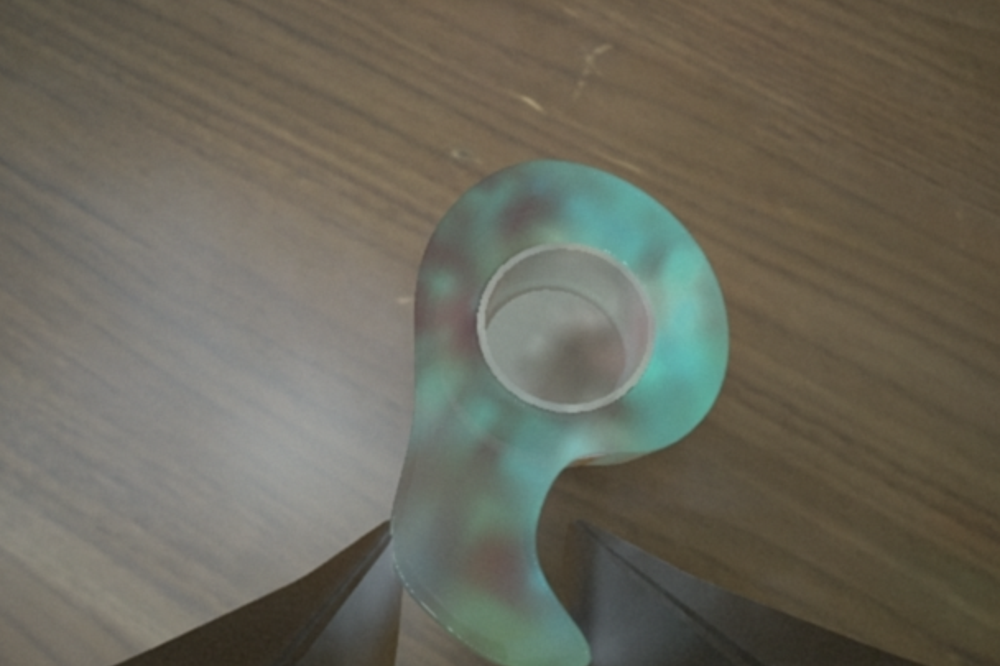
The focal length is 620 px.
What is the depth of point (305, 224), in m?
0.164
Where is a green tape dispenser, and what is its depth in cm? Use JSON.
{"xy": [517, 306], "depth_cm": 12.1}
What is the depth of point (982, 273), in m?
0.162
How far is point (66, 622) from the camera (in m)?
0.146
